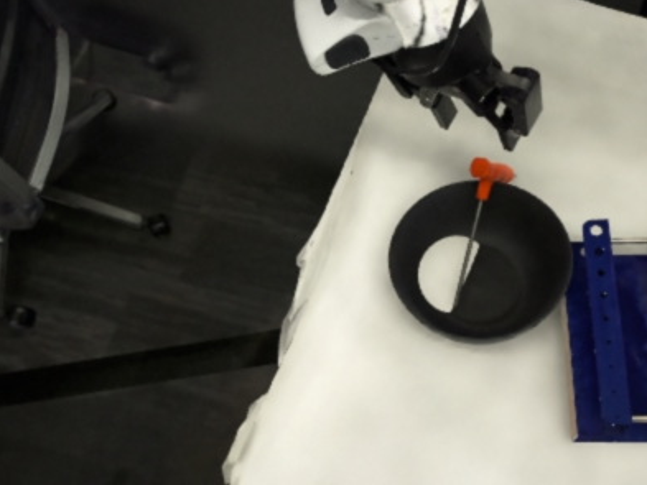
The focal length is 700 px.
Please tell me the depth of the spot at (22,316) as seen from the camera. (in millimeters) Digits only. 1765
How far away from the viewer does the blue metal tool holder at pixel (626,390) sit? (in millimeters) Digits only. 560
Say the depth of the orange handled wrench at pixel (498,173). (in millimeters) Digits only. 673
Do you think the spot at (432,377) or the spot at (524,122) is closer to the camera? spot at (524,122)
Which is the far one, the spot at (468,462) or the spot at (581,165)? spot at (581,165)
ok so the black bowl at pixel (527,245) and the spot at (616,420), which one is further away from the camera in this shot black bowl at pixel (527,245)
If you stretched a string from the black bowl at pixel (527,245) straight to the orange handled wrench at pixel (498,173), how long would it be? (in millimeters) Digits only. 86
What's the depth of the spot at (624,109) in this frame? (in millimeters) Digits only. 772
